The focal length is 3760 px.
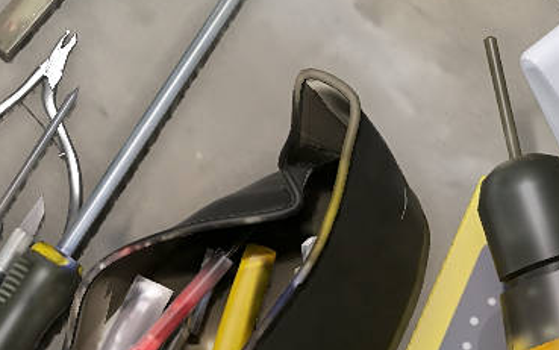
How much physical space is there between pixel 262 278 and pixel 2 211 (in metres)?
0.111

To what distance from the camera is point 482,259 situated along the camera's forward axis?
1492 mm

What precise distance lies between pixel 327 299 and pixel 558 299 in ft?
0.320

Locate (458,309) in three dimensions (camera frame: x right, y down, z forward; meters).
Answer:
(0.071, 0.053, 1.489)

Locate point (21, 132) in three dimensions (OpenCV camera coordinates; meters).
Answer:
(-0.106, -0.018, 1.552)

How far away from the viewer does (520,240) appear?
1.450m

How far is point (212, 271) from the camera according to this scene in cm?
152.2

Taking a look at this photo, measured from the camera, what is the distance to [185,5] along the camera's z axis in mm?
1558

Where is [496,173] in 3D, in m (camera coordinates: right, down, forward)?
(0.084, -0.001, 1.460)

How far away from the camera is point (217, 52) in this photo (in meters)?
1.555

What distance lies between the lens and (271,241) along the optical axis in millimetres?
1541

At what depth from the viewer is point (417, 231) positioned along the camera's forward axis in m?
1.526

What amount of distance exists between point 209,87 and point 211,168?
0.034m

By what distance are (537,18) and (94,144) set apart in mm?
190

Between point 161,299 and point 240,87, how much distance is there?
0.095 m

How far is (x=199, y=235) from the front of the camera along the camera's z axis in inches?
60.70

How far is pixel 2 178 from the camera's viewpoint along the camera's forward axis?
155.0cm
